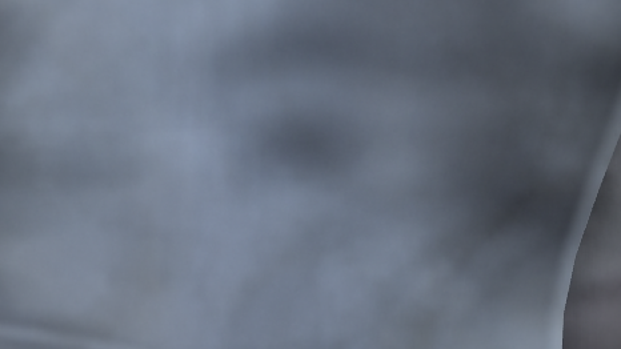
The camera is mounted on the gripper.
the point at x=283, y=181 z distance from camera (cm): 9.4
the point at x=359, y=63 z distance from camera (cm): 8.7
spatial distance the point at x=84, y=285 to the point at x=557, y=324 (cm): 4.0
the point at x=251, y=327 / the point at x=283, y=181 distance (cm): 1.5
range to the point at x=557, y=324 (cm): 10.3
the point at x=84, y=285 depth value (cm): 9.9
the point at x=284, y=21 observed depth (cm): 8.6
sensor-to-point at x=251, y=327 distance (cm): 10.1
